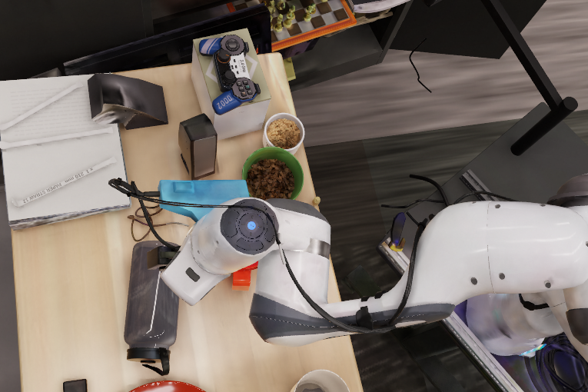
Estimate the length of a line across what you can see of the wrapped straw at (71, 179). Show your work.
Actual size ≈ 20.0 cm
Edges: (13, 203), (116, 161)
Size in pixels = sqrt((116 - 13)^2 + (203 - 161)^2) = 111 px
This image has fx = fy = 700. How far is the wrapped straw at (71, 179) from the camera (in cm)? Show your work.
Depth = focal length * actual size / size in pixels = 700 * 20.0 / 111 = 126.1 cm
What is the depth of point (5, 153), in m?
1.303
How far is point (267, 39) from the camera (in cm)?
191.6
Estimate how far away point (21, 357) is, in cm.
122.7
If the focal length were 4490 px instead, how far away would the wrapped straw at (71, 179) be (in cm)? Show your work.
Depth = focal length * actual size / size in pixels = 4490 * 20.0 / 111 = 809.0 cm
